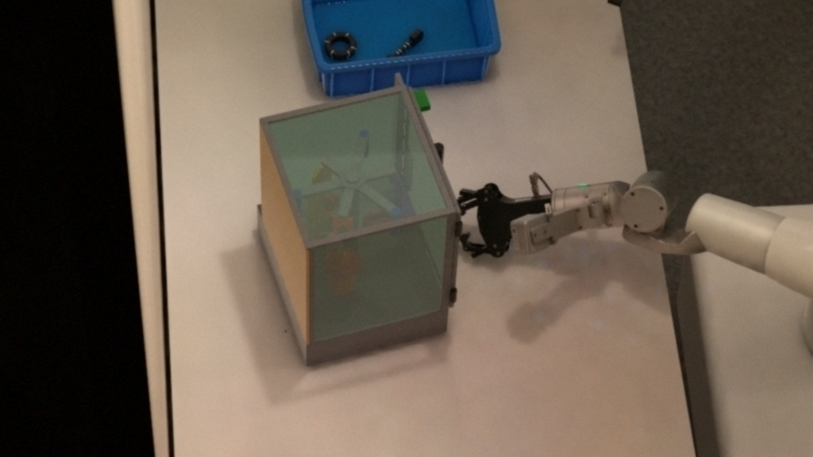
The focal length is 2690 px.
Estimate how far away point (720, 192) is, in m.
4.348
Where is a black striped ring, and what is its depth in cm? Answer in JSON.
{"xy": [342, 37], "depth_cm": 354.3}
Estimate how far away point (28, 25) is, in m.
4.502
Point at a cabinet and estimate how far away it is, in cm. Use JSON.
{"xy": [367, 213], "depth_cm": 308.8}
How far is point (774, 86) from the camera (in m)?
4.475
